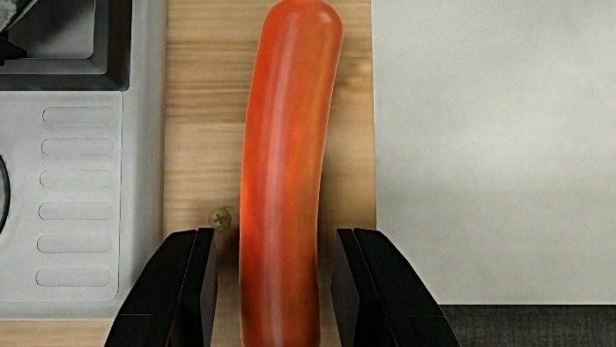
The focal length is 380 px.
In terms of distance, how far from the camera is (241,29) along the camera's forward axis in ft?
0.426

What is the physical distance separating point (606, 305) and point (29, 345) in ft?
3.084

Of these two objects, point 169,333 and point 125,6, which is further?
point 125,6

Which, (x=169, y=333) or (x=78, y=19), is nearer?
(x=169, y=333)

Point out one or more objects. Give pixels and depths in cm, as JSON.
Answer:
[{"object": "orange red sausage", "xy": [280, 207], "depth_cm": 10.6}]

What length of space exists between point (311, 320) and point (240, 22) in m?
0.099

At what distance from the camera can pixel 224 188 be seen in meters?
0.129

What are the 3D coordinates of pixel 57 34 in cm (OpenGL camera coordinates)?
(-8.0, 4.4, -11.0)

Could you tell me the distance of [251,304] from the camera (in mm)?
107

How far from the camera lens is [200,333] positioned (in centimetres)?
9.1

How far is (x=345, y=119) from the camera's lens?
0.134 m

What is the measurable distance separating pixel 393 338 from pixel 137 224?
0.077 meters

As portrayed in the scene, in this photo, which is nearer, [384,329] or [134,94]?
[384,329]

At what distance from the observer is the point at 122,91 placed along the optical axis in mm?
112

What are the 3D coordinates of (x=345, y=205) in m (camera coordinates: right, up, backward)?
(0.012, -0.010, -0.133)

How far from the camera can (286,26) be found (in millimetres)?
105

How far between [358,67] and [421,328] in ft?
0.278

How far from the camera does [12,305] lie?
108 mm
